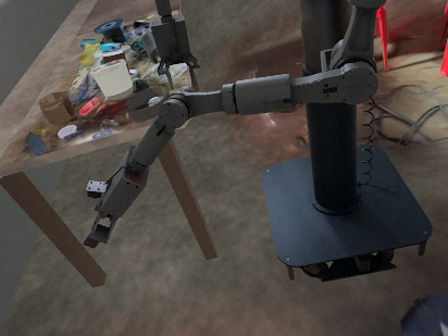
The width across the cream tub located at (113, 85) works out to 0.1 meters.
Along the camera's viewing axis, the cream tub located at (113, 85) is 1.1 meters out.
The direct distance between the blue spool located at (114, 34) and the cream tub located at (113, 85) works out to 0.5 meters.
From the lens, the blue spool located at (114, 34) is about 1.5 meters away.
